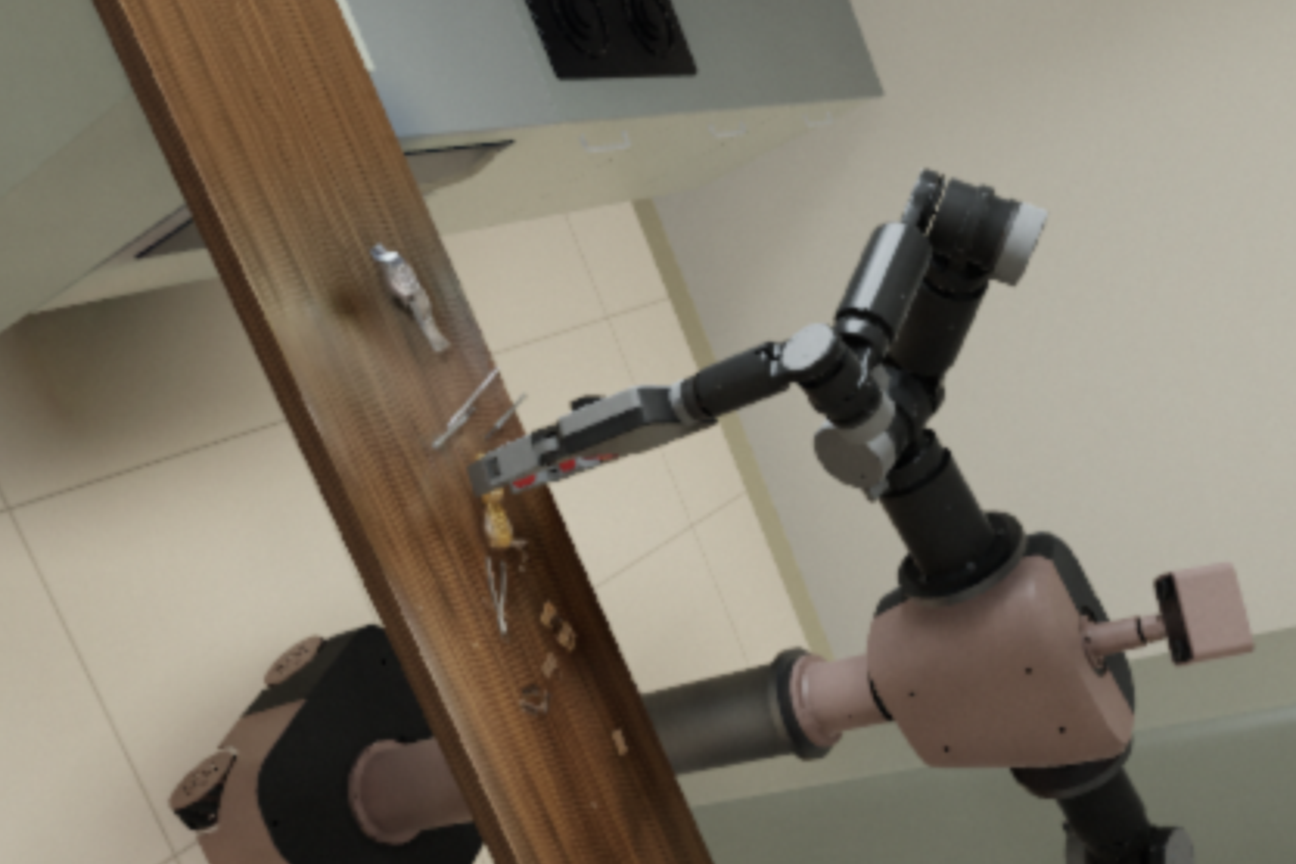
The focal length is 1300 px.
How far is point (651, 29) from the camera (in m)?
2.577
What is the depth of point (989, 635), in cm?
158.6
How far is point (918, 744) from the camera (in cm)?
173.6
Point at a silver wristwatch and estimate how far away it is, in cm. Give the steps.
Location: (396, 271)
Edge pixels: (378, 245), (446, 347)
Span in pixels = sqrt((446 - 378)^2 + (347 - 245)^2) = 123 px
Physical span ≈ 13.4 cm
Distance = focal length * physical span / span in pixels = 1300 * 13.4 / 123 = 141.6 cm
